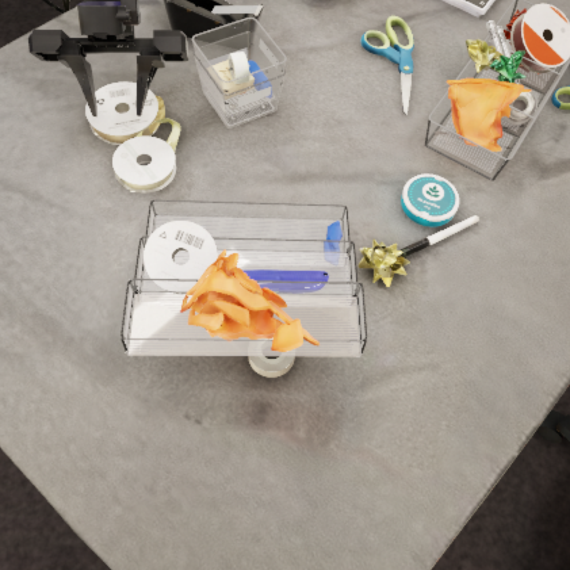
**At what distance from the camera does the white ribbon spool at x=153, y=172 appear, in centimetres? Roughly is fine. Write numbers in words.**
eighty-five centimetres

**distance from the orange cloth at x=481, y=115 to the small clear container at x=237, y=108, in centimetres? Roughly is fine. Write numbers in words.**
thirty-four centimetres

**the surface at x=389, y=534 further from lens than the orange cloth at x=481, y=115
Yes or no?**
no

